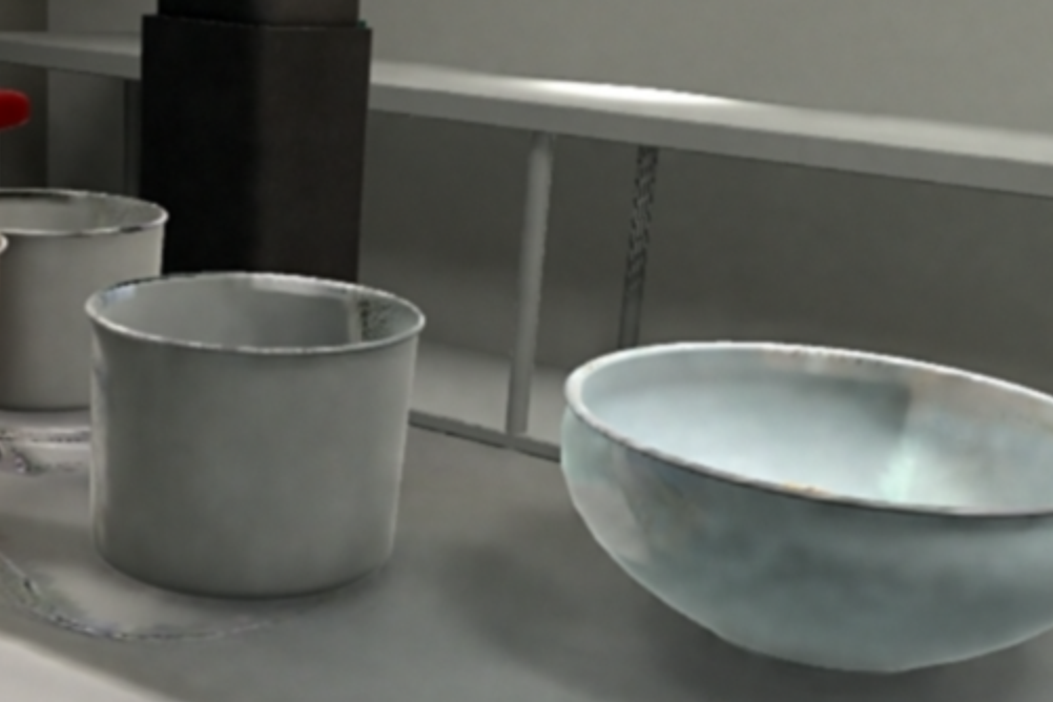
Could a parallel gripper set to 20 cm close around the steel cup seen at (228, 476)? yep
